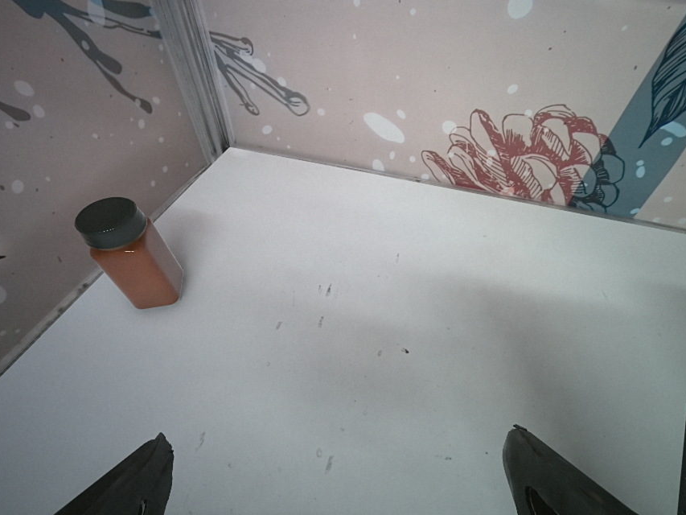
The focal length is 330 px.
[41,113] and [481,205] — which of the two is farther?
[481,205]

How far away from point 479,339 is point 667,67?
1.150 ft

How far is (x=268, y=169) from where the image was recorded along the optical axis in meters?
0.474

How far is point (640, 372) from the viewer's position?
281 mm

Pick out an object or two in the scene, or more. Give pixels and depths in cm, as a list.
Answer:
- reddish-brown spice jar (147, 274): 28.7 cm

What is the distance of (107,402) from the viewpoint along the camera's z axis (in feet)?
0.880

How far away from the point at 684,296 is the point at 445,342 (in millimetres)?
272

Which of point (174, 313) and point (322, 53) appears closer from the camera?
point (174, 313)

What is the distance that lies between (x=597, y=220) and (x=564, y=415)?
0.905ft

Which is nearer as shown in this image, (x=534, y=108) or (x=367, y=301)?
(x=367, y=301)

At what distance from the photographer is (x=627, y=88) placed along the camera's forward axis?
0.352 metres

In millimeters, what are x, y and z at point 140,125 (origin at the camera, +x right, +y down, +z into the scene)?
(-258, -169, 427)

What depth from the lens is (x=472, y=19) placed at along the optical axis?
351 mm

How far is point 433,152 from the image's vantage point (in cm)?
46.7

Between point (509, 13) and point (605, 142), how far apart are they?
19.7 centimetres

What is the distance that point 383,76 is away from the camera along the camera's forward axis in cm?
41.9

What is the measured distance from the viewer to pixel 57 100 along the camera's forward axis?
335mm

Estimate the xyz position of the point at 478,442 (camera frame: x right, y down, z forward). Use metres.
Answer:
(0.105, 0.143, 0.247)
